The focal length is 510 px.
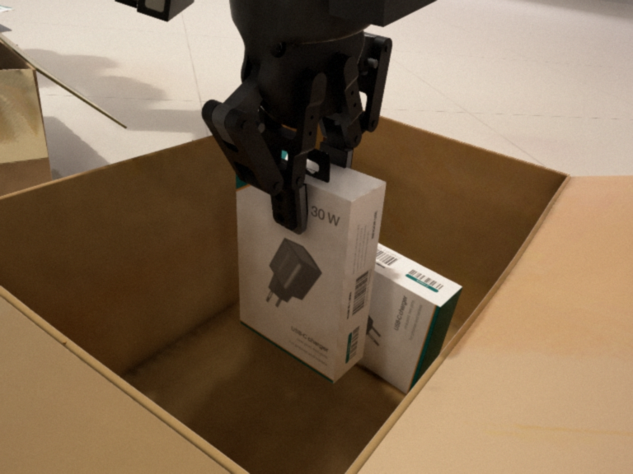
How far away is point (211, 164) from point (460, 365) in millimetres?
260

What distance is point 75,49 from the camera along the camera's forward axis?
1.209 m

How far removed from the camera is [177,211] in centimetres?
38.6

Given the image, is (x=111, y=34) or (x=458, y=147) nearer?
(x=458, y=147)

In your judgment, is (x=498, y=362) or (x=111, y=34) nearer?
(x=498, y=362)

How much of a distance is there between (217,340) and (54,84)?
777mm

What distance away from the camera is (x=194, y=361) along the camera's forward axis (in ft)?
1.412

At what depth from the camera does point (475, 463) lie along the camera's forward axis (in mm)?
159

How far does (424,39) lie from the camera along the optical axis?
191.0 centimetres

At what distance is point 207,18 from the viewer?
173.2 centimetres

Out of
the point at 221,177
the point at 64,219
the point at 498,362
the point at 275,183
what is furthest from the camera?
the point at 221,177

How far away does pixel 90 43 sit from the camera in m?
1.275

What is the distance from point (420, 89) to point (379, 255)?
98.1 cm

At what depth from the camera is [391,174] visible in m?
0.489

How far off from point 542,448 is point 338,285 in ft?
0.594

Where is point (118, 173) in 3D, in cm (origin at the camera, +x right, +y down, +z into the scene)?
(-12.6, -4.1, 32.7)

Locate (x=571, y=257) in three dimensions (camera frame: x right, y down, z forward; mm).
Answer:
(136, 11, 274)
